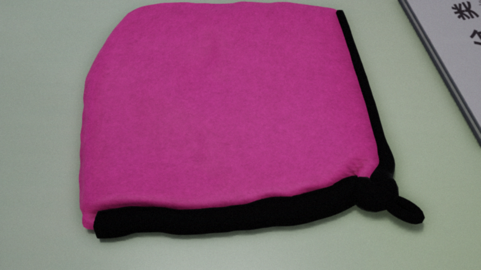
the pink cloth near (x=290, y=126) depth value: 30.3 cm
width of the pink cloth near (x=290, y=126): 16.9 cm
